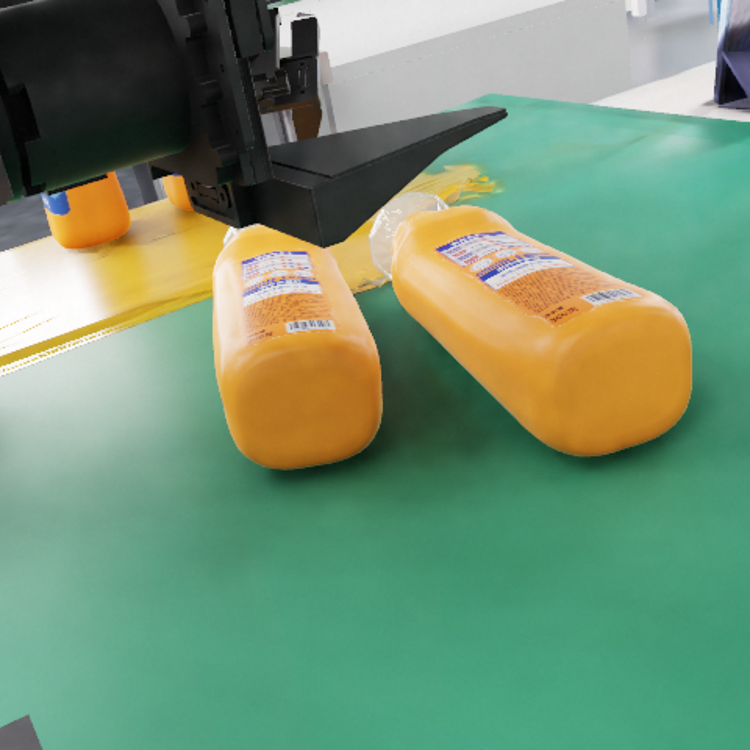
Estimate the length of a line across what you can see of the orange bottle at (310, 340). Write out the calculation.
Actual size ≈ 8.1 cm
Edge pixels: (214, 357), (370, 331)
Size in the image = √((370 - 214)² + (357 - 331)²) = 158 px
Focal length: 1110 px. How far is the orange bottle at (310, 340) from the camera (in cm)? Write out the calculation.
Distance from the camera = focal length · actual size / size in the image = 1110 · 8.1 / 158 = 56.9 cm
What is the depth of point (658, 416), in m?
0.512
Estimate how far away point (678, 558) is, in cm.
44.3
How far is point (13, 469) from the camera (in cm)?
64.0
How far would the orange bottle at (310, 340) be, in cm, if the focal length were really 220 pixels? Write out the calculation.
Distance from the camera = focal length · actual size / size in the image = 220 · 8.1 / 158 = 11.3 cm
